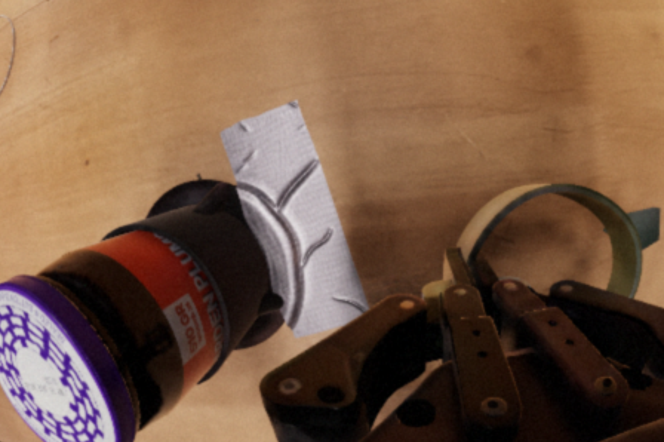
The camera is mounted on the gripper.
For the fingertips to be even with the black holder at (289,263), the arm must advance 3 cm.
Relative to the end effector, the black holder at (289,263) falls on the left.
